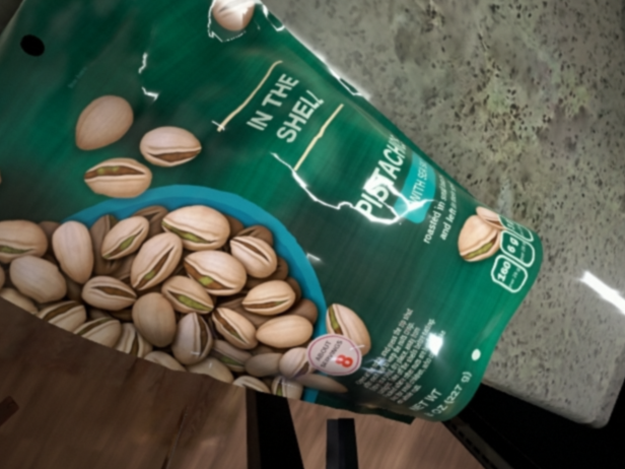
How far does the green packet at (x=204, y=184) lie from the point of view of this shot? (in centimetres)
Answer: Approximately 9.0 centimetres.
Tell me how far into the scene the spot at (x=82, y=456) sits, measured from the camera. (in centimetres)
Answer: Approximately 91.2 centimetres.
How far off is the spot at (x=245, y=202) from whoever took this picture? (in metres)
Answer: Approximately 0.088 metres.
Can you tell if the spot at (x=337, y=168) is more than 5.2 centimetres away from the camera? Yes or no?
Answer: Yes.
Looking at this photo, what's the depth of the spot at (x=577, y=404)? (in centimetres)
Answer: Approximately 18.7 centimetres.
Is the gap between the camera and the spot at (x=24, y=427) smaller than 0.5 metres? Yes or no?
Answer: No.
